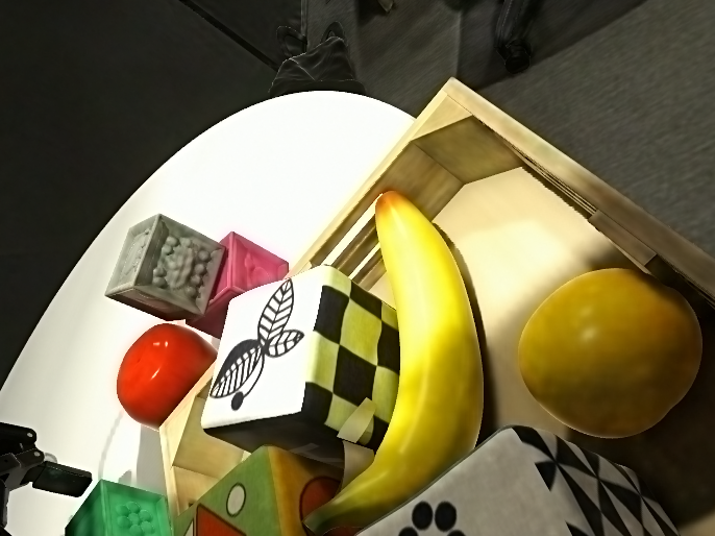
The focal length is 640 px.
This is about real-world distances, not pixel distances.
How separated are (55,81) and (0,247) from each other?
1.670ft

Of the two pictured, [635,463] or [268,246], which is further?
[268,246]

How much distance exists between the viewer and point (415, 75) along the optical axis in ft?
6.130

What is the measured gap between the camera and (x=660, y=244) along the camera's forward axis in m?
0.218

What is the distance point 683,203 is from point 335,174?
2.729ft

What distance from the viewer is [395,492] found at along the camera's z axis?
0.254 m

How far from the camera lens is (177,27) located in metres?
1.962

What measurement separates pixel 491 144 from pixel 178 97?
163.7 centimetres

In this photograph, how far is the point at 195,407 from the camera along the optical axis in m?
0.392

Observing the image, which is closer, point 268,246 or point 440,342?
point 440,342

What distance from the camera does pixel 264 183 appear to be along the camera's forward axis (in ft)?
1.878

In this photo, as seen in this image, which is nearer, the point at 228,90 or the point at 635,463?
the point at 635,463

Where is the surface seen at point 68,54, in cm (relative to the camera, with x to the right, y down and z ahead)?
(-72.6, -53.5, 155.4)

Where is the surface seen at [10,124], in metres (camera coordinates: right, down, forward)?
(-0.751, -0.311, 1.326)

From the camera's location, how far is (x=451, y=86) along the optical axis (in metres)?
0.338

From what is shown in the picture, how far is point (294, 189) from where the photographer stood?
527 mm

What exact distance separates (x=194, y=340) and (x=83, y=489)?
0.473 feet
